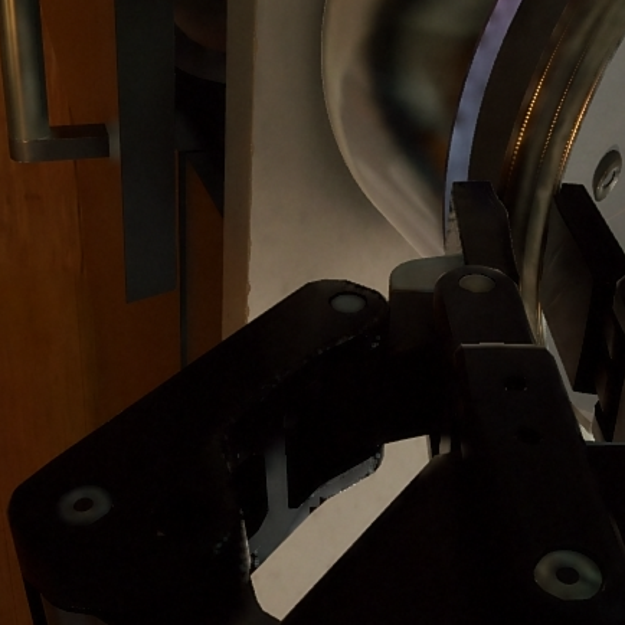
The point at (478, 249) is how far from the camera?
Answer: 14.3 centimeters
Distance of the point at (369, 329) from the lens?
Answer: 12.0 centimeters
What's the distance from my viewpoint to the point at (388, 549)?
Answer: 8.9 centimeters
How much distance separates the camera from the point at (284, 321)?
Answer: 12.0 centimeters
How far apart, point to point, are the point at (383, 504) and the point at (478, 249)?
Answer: 25.3 centimeters
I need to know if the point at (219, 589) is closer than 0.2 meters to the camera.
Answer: Yes
